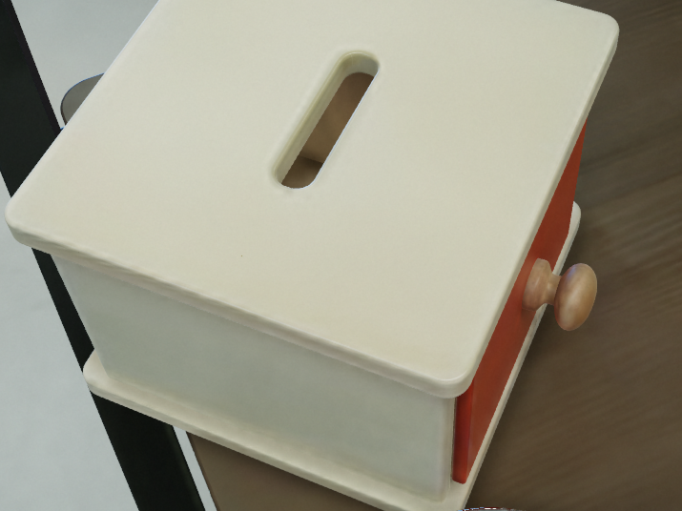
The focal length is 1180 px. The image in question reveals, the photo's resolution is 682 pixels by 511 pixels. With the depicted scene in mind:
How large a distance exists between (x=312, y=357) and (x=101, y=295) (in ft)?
0.251

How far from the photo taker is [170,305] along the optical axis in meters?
0.365

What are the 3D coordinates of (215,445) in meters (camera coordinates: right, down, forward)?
(-0.046, 0.069, 0.430)

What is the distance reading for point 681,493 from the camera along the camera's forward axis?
40.8 cm

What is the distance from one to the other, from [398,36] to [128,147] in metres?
0.095

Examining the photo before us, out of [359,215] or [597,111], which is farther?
[597,111]

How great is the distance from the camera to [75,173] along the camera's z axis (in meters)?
0.362

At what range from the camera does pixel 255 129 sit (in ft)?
1.208

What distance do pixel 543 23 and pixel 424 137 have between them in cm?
6.2

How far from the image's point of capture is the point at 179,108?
0.375 m

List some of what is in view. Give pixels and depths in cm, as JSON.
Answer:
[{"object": "wooden box", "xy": [218, 206], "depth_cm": 35.2}]

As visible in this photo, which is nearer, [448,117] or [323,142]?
[448,117]

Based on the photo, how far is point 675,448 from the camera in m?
0.418

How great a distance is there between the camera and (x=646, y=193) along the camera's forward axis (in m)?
0.485

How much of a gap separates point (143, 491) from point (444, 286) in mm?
301

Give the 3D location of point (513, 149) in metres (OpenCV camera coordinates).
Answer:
(0.052, -0.032, 0.358)

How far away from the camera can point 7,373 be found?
127.1 cm

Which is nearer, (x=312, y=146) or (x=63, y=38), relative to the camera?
(x=312, y=146)
